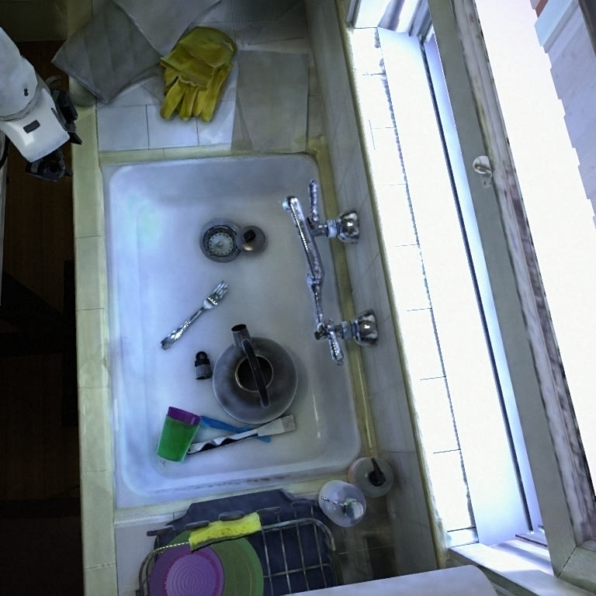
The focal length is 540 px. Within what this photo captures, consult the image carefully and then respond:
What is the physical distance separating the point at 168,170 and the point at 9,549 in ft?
4.583

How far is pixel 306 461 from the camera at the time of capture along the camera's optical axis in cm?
119.5

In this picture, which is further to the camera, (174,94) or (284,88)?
(284,88)

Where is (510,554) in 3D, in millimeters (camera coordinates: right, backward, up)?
(285, -727, -344)

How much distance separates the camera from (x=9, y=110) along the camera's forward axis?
0.679m

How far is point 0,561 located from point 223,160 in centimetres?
151.4

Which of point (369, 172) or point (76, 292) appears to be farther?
point (76, 292)

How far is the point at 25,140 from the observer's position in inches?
27.66

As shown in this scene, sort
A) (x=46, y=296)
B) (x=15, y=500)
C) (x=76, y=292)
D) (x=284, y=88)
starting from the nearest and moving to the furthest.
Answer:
(x=76, y=292) < (x=284, y=88) < (x=15, y=500) < (x=46, y=296)

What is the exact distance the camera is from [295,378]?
46.38 inches

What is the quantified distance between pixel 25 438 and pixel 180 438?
1023 millimetres

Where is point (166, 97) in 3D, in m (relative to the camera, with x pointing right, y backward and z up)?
(-0.291, -1.198, 0.443)

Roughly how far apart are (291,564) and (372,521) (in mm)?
172

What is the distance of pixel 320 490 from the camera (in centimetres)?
104.1

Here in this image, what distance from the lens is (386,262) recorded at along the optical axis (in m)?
0.886

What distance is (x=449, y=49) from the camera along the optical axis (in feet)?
2.321

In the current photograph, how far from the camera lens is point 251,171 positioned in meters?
1.287
